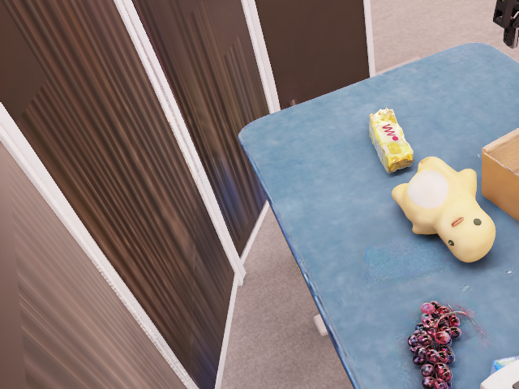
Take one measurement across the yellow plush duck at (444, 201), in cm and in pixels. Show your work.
Real size: about 16.8 cm
Edge pixels: (410, 181), (495, 232)
Size in pixels = sqrt((495 - 410)^2 + (232 - 181)^2) = 99 px
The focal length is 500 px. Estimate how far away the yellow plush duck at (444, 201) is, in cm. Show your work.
Distance = focal length * real size / size in pixels = 500 * 16.8 / 99 = 84.8 cm
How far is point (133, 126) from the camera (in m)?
1.16
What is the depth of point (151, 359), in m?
1.03
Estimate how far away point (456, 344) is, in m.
0.79
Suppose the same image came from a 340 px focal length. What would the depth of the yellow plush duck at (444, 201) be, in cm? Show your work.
Distance = focal length * real size / size in pixels = 340 * 16.8 / 99 = 57.7 cm
